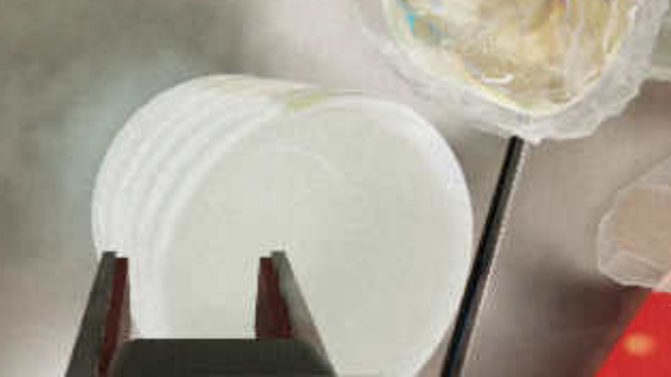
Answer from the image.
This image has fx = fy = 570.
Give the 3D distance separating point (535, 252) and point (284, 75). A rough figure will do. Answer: 9 inches.
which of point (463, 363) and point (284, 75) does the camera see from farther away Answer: Point (463, 363).
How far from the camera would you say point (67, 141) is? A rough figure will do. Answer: 9 inches.
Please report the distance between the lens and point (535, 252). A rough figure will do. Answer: 17 inches.
